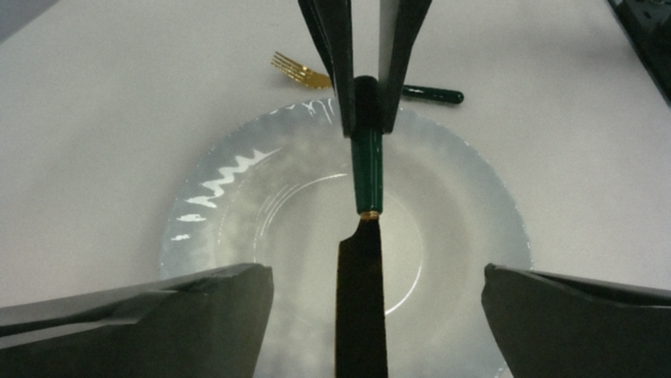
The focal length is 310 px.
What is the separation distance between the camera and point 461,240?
195mm

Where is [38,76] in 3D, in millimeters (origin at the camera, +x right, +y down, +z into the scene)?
(-305, -115, 317)

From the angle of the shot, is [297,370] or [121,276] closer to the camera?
[297,370]

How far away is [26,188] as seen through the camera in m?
0.242

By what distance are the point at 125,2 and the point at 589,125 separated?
1.812 feet

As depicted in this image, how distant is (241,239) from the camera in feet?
0.671

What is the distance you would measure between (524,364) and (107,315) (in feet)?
0.273

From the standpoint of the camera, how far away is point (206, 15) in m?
0.387

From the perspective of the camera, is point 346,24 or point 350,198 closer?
point 346,24

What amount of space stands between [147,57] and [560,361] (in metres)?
0.412

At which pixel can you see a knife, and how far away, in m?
(360, 325), 0.102 m

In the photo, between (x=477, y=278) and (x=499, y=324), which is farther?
(x=477, y=278)

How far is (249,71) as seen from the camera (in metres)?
0.326

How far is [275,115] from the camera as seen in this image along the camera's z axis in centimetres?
23.2

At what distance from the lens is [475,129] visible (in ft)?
0.925

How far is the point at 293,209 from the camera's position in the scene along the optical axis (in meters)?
0.228

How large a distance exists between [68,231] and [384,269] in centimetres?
22.5

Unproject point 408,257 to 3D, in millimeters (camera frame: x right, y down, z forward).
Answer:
(49, 46, 209)

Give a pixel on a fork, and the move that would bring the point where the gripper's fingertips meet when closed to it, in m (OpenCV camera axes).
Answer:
[455, 100], offset (0.101, -0.104, 0.204)
